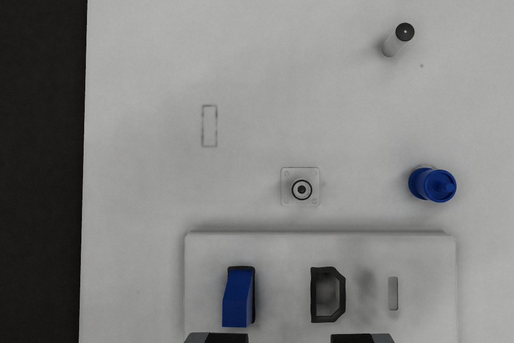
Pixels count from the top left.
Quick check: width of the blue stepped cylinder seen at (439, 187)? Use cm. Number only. 1.3
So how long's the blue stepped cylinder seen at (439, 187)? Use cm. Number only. 2.0
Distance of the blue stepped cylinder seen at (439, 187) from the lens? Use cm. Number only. 12.3
